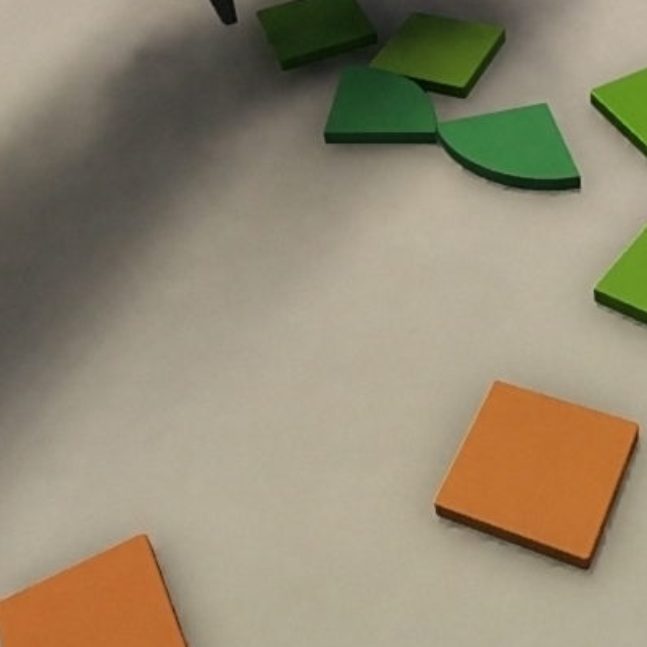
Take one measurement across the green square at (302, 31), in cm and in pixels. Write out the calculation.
Actual size ≈ 2.6 cm
Opposite edges: (267, 42), (364, 13)
Size in pixels = √((364 - 267)² + (42 - 13)²) = 101 px
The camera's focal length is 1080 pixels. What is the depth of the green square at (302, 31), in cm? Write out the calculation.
Depth = focal length × actual size / size in pixels = 1080 × 2.6 / 101 = 27.8 cm
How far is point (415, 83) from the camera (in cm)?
25.9
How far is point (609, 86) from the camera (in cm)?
24.3
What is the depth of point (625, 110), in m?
0.236
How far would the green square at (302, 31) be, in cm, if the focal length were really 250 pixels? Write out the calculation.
Depth = focal length × actual size / size in pixels = 250 × 2.6 / 101 = 6.4 cm
